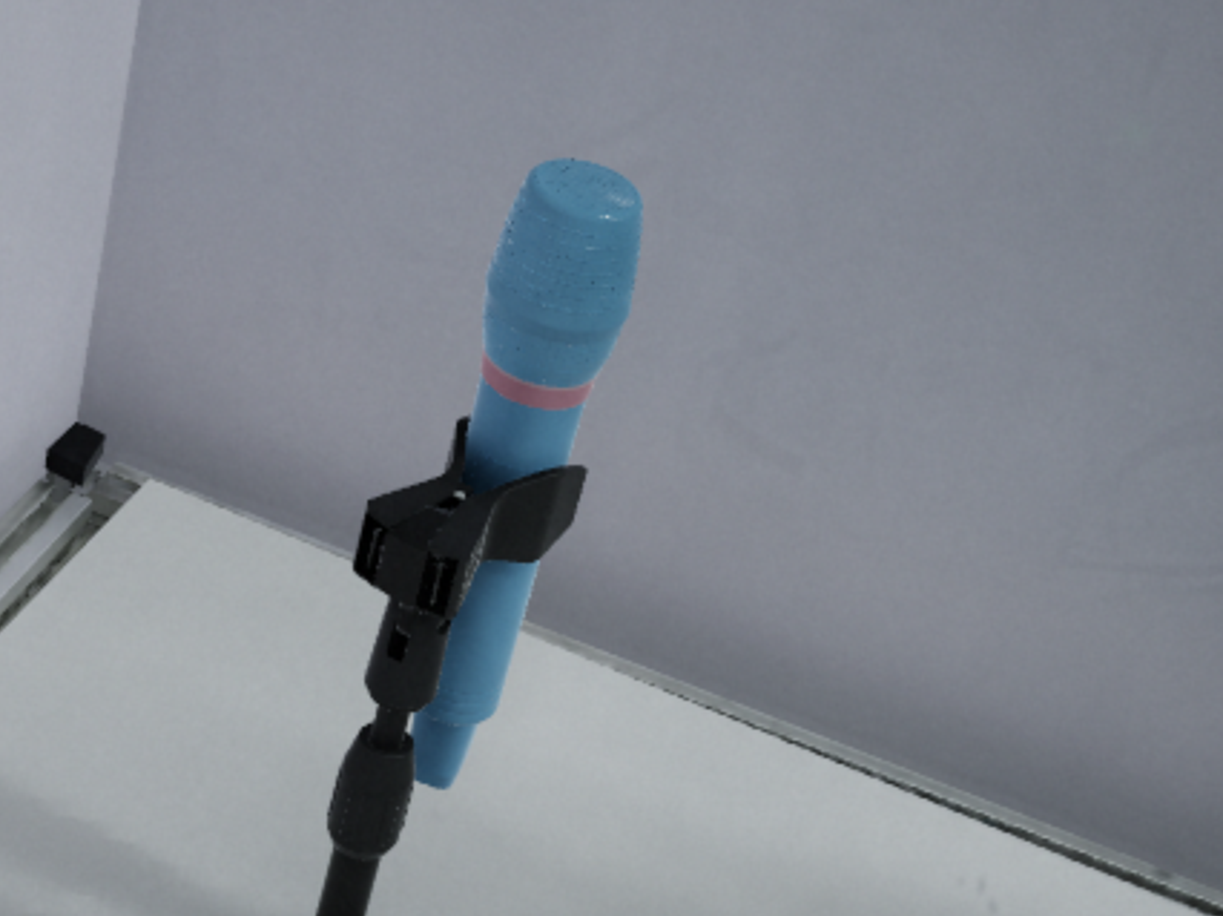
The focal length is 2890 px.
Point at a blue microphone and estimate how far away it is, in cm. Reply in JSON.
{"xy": [561, 328], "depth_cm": 87.8}
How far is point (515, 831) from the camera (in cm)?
117.0
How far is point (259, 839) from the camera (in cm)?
113.1
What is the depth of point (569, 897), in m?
1.145
